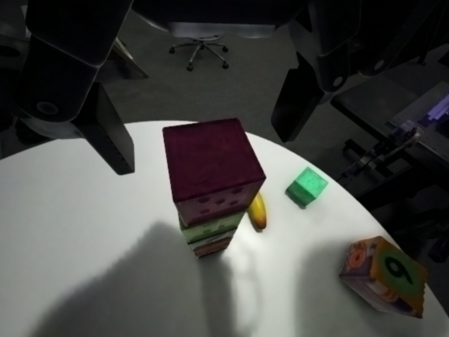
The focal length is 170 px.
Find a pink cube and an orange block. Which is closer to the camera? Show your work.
Pink cube: at (201, 151), depth ≈ 10.9 cm
Orange block: at (383, 261), depth ≈ 26.6 cm
Comparison: 10.9 < 26.6
Answer: pink cube
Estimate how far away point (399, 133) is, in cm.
38.9
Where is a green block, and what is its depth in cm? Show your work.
Pixel: (306, 183)
Endpoints: (296, 199), (318, 174)
Size in pixels = √((318 - 296)² + (199 - 174)²) = 33 px
True size ≈ 7.3 cm
Distance from the camera = focal length × true size / size in pixels = 170 × 7.3 / 33 = 37.6 cm
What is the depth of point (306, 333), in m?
0.27
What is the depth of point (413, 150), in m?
0.42
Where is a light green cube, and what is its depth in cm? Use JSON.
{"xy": [200, 231], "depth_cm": 16.1}
